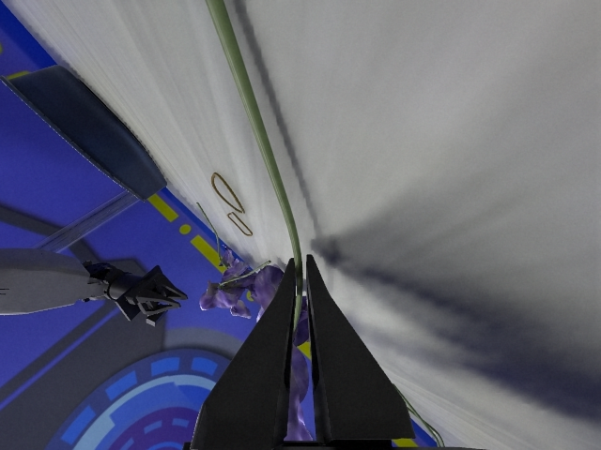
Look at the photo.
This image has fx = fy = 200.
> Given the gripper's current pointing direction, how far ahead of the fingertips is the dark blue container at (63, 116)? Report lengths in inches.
The along-axis distance from the fingertips to the dark blue container at (63, 116) works out to 8.3 in.
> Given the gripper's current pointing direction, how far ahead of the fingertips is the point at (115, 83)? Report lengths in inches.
The along-axis distance from the fingertips to the point at (115, 83) works out to 5.3 in.
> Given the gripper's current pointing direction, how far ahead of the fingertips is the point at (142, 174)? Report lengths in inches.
The along-axis distance from the fingertips to the point at (142, 174) works out to 9.8 in.
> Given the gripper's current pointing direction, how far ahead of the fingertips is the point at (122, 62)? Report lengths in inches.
The along-axis distance from the fingertips to the point at (122, 62) works out to 3.4 in.
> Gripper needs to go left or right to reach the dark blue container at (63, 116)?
For alignment with the dark blue container at (63, 116), the direction of travel is left.
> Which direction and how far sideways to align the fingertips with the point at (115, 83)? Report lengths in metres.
Laterally, the point at (115, 83) lies away from the gripper tips by 0.161 m to the left.
